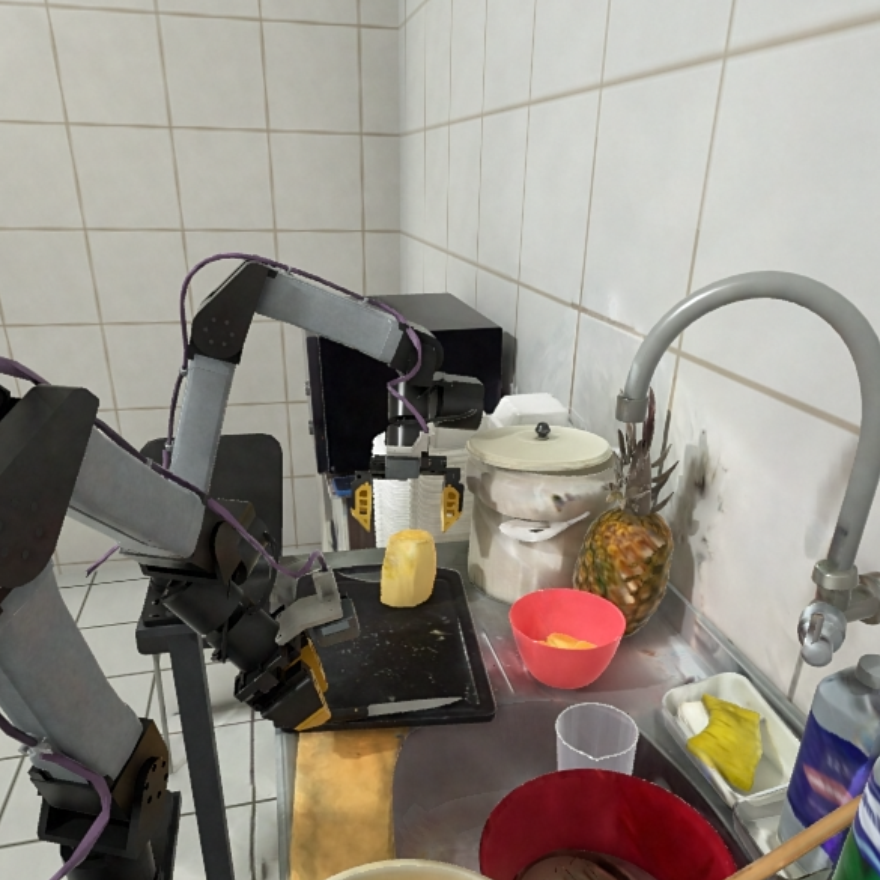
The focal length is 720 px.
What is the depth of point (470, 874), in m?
0.526
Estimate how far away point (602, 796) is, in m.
0.725
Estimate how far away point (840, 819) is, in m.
0.554
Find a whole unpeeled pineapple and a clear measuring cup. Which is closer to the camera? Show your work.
Whole unpeeled pineapple: at (632, 581), depth ~ 89.1 cm
Clear measuring cup: at (609, 728), depth ~ 79.5 cm
Comparison: 79.5 < 89.1
Answer: clear measuring cup
